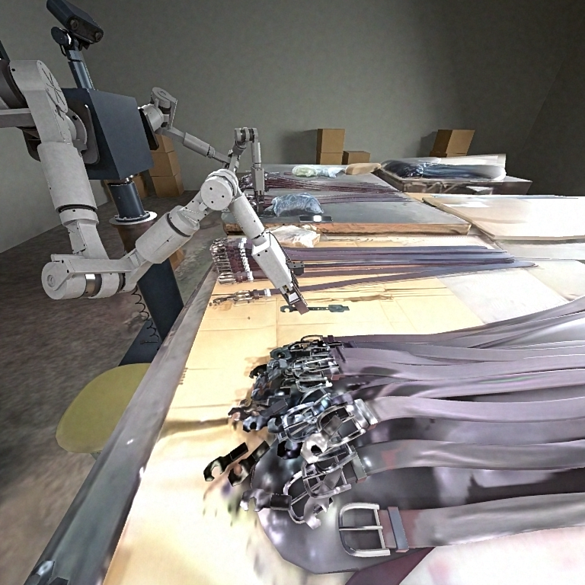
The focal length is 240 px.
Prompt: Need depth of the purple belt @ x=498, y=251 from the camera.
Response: 0.973 m

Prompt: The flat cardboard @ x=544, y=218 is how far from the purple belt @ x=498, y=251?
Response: 0.633 m

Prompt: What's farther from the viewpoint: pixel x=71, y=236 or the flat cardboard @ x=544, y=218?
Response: the flat cardboard @ x=544, y=218

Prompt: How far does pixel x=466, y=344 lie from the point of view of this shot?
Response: 0.576 m

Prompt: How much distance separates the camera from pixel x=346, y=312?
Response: 0.712 m

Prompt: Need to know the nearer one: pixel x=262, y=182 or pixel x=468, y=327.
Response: pixel x=468, y=327

